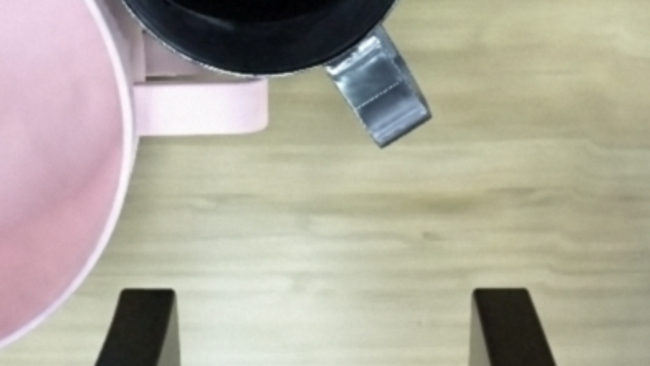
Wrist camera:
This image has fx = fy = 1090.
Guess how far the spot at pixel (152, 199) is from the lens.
13.1 in

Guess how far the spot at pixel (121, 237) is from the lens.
13.3 in

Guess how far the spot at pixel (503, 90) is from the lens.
12.9 in

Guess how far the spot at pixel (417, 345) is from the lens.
14.1 in

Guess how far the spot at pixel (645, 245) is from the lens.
13.7 in

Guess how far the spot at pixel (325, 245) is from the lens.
13.5 in

